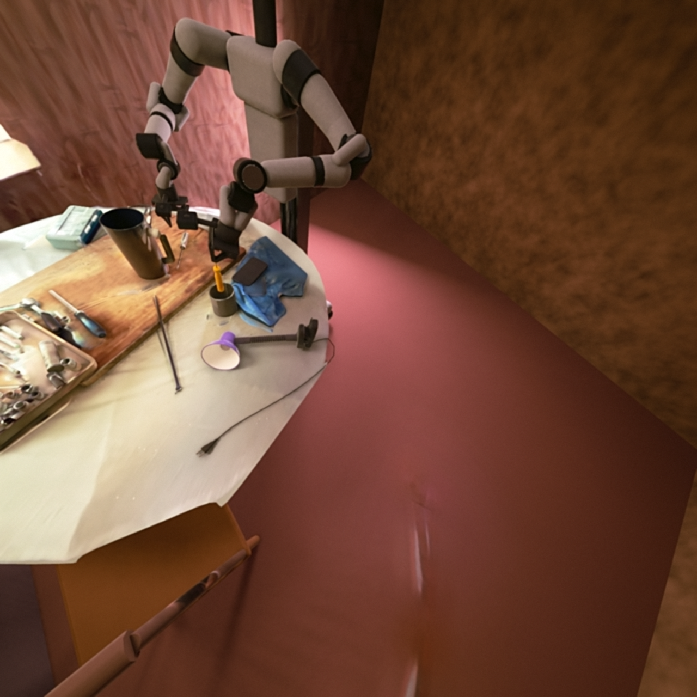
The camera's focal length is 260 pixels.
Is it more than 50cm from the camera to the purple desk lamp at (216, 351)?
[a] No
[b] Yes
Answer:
[b]
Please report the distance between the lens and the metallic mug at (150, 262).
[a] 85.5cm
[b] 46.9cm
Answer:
[a]
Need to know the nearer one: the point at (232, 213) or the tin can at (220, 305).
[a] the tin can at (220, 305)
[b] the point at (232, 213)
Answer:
[b]
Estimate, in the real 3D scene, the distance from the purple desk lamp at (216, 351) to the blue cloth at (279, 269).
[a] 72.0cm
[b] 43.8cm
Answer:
[b]
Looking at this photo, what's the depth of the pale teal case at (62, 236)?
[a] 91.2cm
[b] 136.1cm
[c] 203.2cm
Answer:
[a]
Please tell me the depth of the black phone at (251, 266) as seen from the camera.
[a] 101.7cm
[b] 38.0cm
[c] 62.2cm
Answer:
[a]
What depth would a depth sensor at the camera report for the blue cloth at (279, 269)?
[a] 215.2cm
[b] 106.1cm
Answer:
[b]
